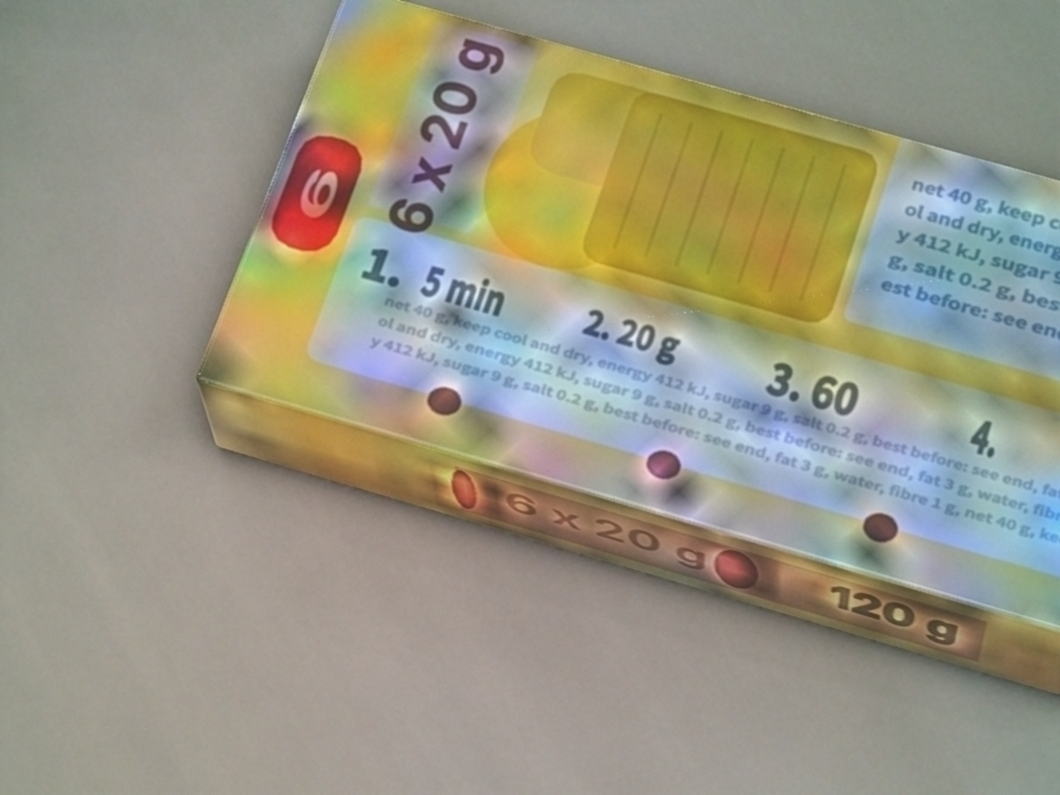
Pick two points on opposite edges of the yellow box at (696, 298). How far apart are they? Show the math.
Actual size ~ 7.7 cm
Edges: (618, 564), (756, 97)
Size in pixels = sqrt((756 - 618)**2 + (564 - 97)**2) = 487 px
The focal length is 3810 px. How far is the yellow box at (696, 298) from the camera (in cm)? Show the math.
Distance from the camera = focal length * actual size / size in pixels = 3810 * 7.7 / 487 = 60.2 cm
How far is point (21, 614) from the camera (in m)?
0.603
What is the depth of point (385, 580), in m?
0.603
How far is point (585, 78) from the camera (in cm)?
60.3
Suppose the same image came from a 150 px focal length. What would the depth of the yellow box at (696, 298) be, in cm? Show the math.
Distance from the camera = focal length * actual size / size in pixels = 150 * 7.7 / 487 = 2.4 cm
